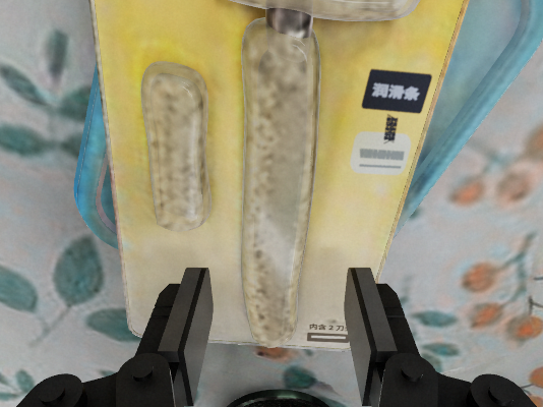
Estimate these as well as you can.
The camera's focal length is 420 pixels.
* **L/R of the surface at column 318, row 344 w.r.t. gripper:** Right.
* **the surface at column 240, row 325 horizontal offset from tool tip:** Left 16 millimeters.
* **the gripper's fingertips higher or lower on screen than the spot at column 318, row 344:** Higher.
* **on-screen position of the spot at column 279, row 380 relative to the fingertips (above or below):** Below.
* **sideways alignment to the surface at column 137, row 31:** Left 38 millimeters.
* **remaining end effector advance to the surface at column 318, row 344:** 21 millimeters.
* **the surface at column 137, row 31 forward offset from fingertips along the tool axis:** 20 millimeters.
